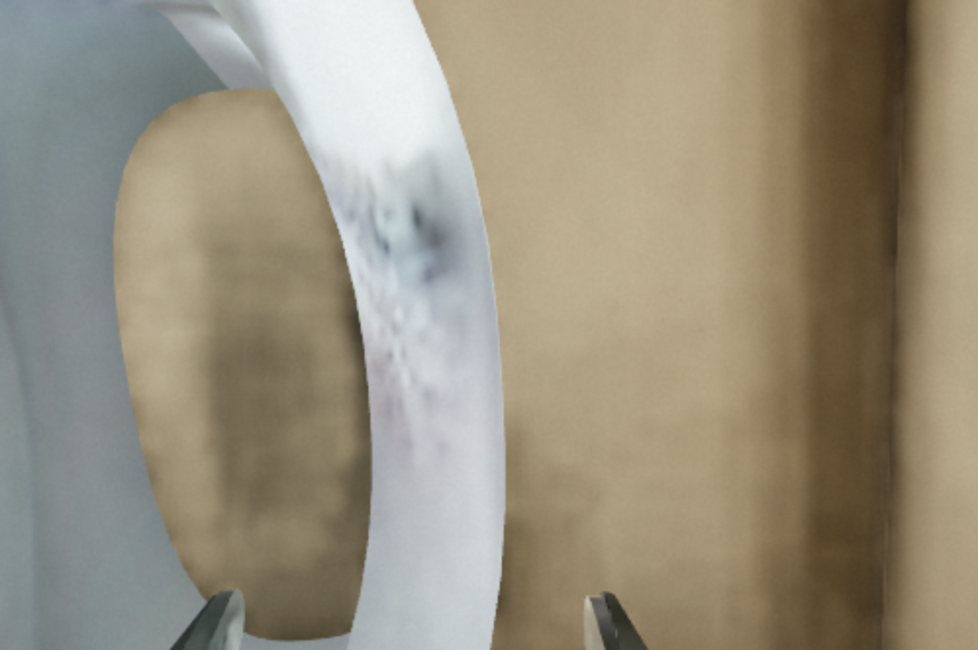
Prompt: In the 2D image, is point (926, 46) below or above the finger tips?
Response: Above.

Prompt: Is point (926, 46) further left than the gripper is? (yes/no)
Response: No.

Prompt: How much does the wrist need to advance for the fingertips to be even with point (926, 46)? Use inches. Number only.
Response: 3.6

